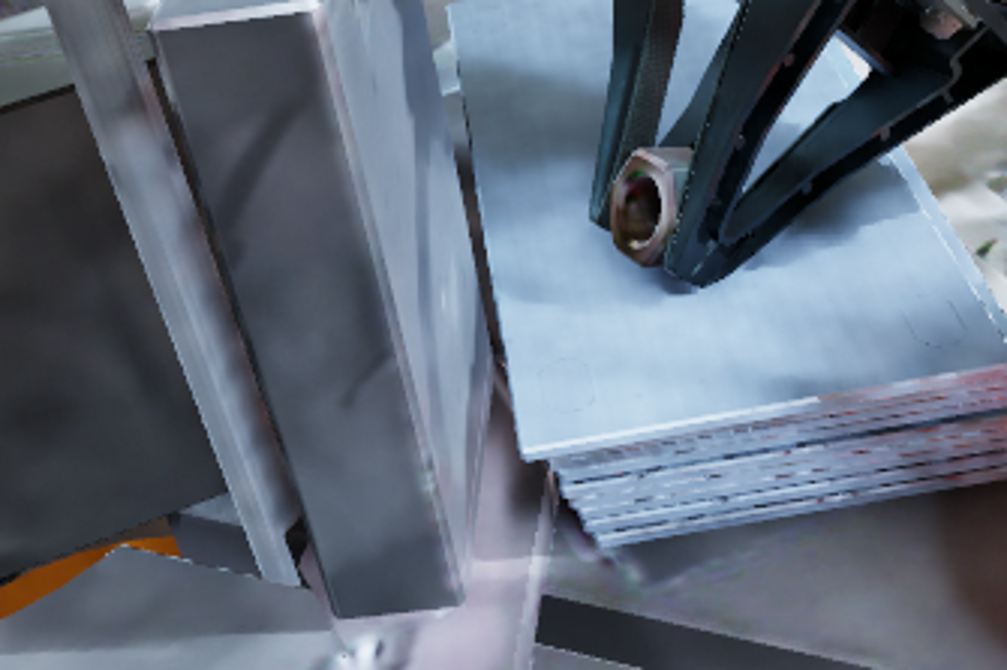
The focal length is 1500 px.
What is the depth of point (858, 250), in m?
0.31
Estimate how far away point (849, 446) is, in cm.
28.6
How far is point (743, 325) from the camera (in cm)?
29.7
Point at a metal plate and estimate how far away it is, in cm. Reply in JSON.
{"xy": [975, 419], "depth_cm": 28.5}
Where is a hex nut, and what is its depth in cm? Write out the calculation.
Pixel: (650, 175)
Endpoints: (634, 260), (655, 147)
Span in the image = √((655 − 634)² + (260 − 147)²) = 115 px
Real span ≈ 2.4 cm
Depth = focal length × real span / span in the image = 1500 × 2.4 / 115 = 31.3 cm
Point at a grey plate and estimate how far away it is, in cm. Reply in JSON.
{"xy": [936, 217], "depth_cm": 32.2}
